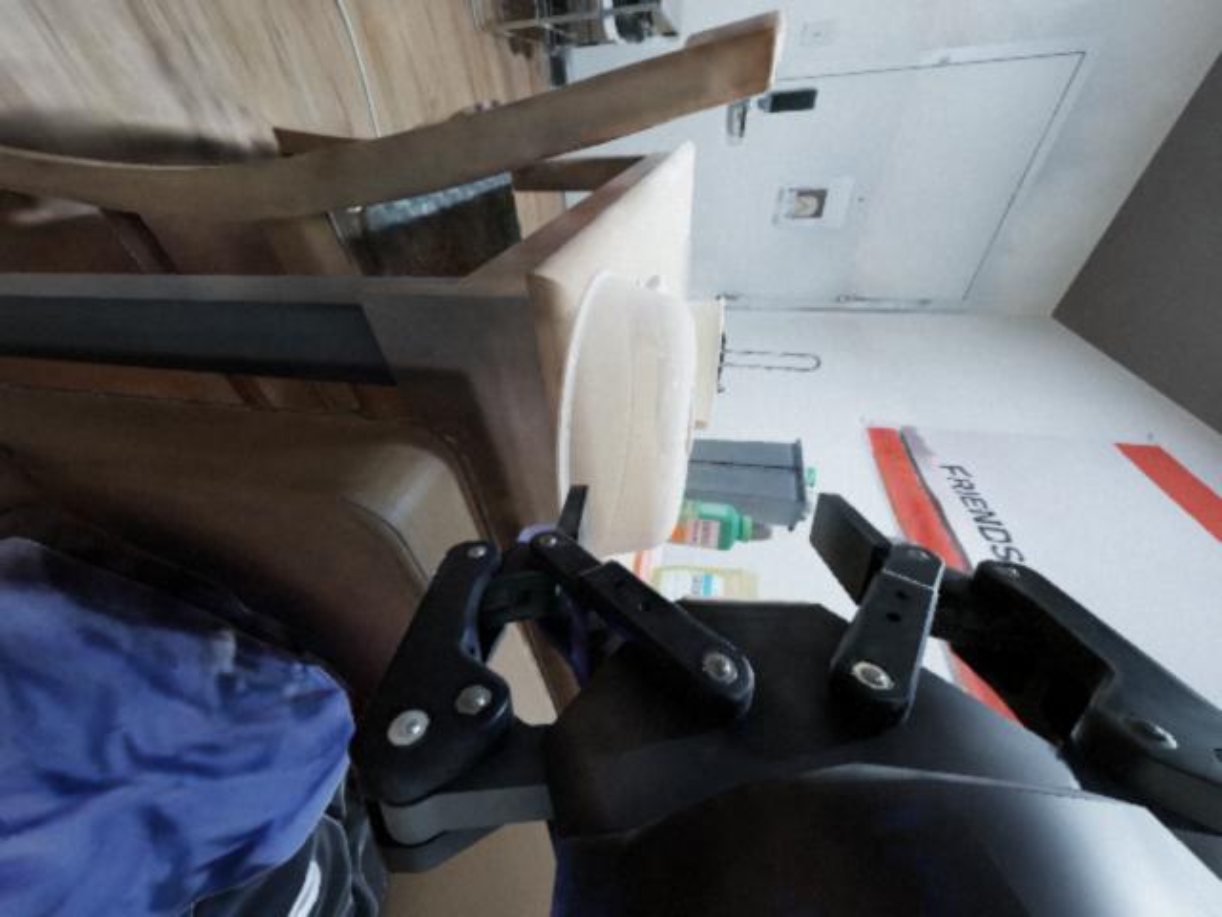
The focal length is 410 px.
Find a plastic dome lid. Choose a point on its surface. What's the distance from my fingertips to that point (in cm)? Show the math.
Where the fingertips would meet: pixel (696, 497), depth ≈ 17.0 cm
Plastic dome lid: pixel (652, 432), depth ≈ 21.1 cm
Ahead = object depth - fingertip depth = 21.1 - 17.0 = 4.1 cm
Right of the fingertips ≈ -1.4 cm
Down from the fingertips ≈ -2.9 cm
Total distance = √(ahead² + right² + down²) = √(4.1² + (-1.4)² + (-2.9)²) = 5.2 cm
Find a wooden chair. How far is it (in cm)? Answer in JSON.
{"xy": [371, 220], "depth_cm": 45.0}
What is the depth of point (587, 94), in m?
0.309
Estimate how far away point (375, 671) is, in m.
0.373
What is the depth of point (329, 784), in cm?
24.4
